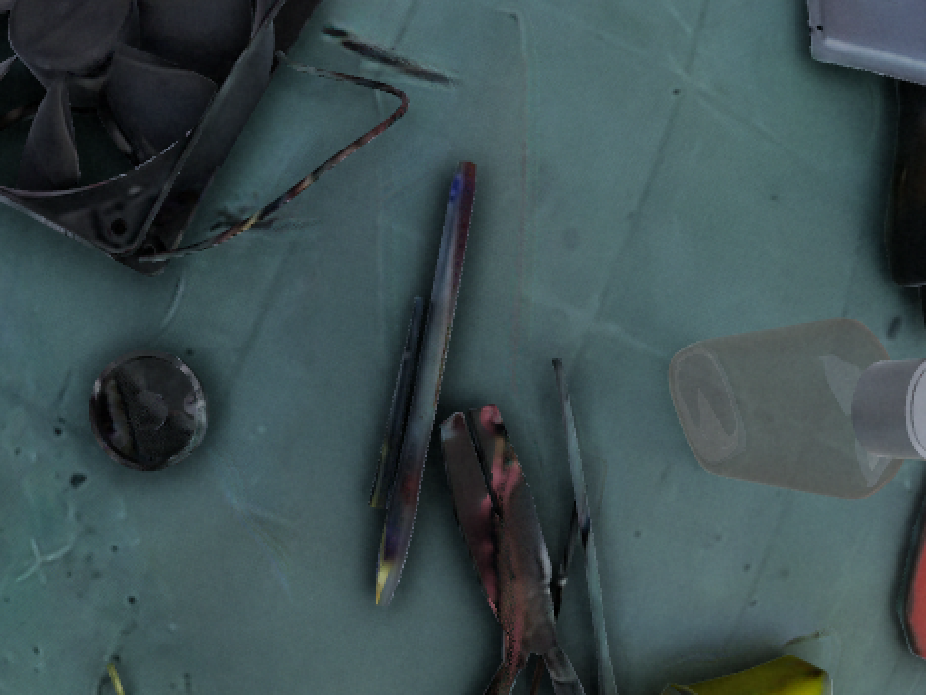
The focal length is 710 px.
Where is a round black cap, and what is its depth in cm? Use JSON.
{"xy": [145, 402], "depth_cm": 20.7}
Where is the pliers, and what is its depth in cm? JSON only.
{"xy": [517, 533], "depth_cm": 21.2}
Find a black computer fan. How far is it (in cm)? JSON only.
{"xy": [141, 24], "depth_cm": 19.7}
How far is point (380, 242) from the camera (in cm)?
22.4
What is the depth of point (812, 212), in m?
0.239
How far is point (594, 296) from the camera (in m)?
0.229
